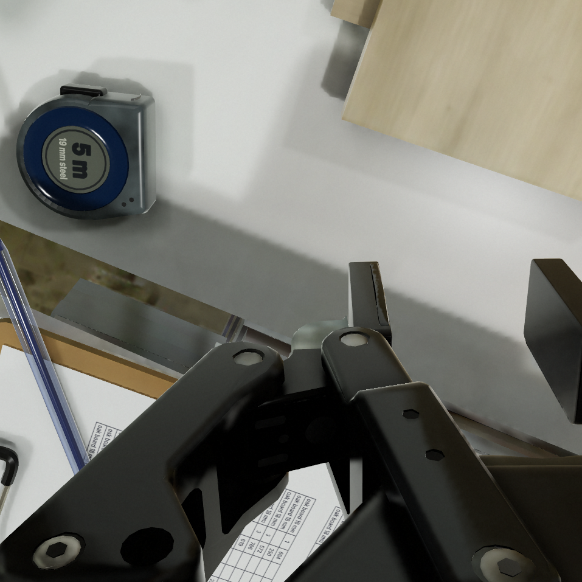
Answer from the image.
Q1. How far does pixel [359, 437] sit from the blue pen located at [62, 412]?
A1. Around 20.3 centimetres, point to point.

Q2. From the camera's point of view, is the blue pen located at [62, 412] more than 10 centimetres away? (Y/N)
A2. Y

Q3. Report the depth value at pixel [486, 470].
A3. Depth: 8.6 centimetres.

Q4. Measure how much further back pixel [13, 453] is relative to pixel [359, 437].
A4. Pixel [13, 453] sits 18.7 centimetres further back.

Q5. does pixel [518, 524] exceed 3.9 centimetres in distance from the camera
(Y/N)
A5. Y

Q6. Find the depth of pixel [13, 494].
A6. The camera is 30.5 centimetres from pixel [13, 494].

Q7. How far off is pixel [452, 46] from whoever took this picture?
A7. I'd estimate 32.8 centimetres.

